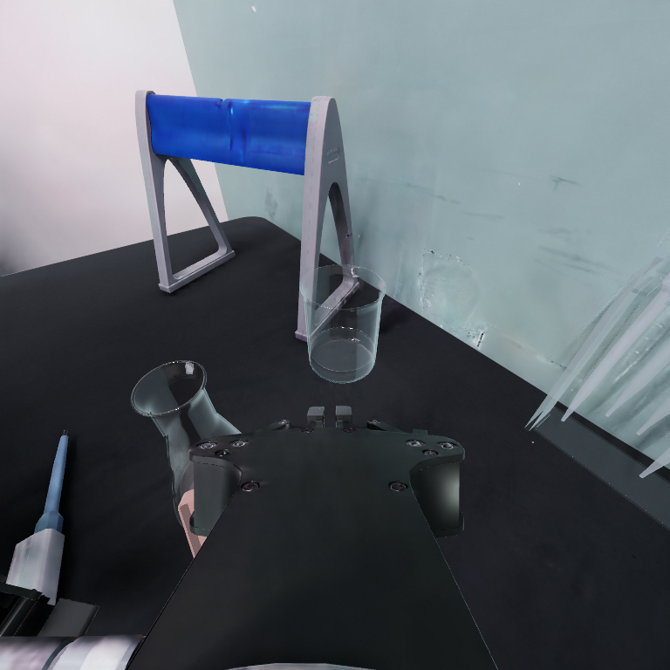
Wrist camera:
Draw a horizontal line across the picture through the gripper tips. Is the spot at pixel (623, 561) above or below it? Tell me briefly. The spot at pixel (623, 561) appears below the gripper tips in the picture.
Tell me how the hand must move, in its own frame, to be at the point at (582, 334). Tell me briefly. 25.5cm right, 4.6cm up and 14.7cm forward in the gripper frame.
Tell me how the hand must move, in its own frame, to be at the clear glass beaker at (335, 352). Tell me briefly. 0.3cm right, 2.5cm up and 17.6cm forward in the gripper frame.
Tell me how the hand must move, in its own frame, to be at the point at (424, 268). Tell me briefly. 13.3cm right, 14.0cm up and 28.3cm forward in the gripper frame.
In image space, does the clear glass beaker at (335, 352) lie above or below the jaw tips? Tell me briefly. The clear glass beaker at (335, 352) appears above the jaw tips in the picture.
